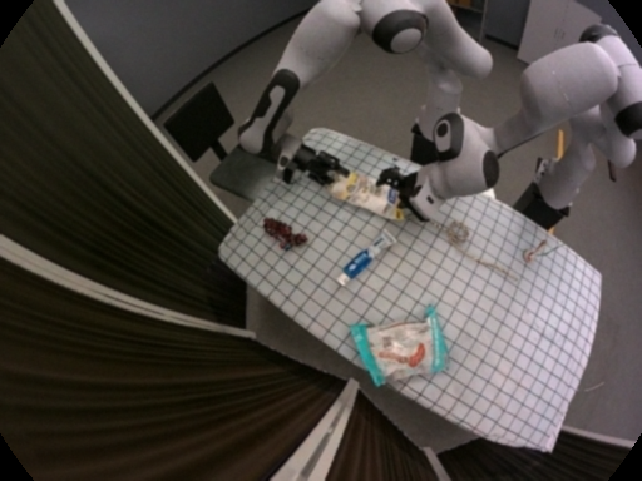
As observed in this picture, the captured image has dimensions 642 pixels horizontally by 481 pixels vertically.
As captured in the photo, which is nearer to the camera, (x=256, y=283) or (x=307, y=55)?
(x=307, y=55)

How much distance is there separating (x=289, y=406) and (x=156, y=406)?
315 millimetres

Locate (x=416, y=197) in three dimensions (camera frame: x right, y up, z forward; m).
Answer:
(0.199, 0.090, 0.506)

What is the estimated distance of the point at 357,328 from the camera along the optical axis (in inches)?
23.12

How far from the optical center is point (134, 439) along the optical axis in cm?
14.6

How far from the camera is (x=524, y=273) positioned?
58.3cm

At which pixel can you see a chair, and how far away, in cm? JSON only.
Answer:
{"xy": [199, 123], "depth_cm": 112.9}

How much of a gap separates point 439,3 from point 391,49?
0.167 meters

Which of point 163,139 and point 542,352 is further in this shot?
point 163,139

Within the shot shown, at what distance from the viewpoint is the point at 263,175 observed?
127.2 centimetres

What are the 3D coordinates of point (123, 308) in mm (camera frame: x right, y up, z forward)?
(-534, -185, 538)

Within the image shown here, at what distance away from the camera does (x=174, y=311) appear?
78.2cm

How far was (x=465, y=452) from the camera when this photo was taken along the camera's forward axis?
76.0cm

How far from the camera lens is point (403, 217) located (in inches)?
28.23

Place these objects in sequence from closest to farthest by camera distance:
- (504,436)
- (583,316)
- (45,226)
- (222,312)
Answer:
(45,226) → (504,436) → (583,316) → (222,312)

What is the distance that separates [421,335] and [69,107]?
3.483 ft

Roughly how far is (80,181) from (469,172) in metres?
0.884

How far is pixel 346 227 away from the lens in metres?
0.745
